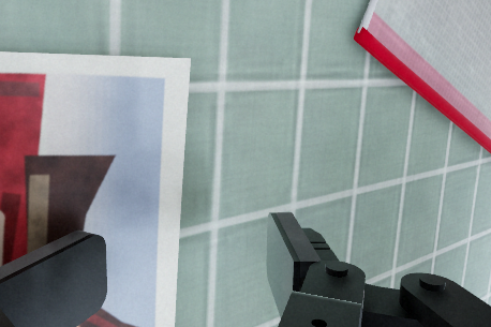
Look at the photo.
Side offset from my fingertips to the spot at [234, 271]?
18 mm right
Check whether the spot at [257, 184] lies right of the TCP.
1: Yes
2: No
1: Yes
What depth does the camera see the spot at [257, 184] at?
1: 181 mm
2: 255 mm
3: 360 mm
4: 128 mm
1: 181 mm
Question for the scene: gripper goes 65 mm ahead in its facing direction — is the spot at [234, 271] still beyond it?
1: Yes
2: No
2: No
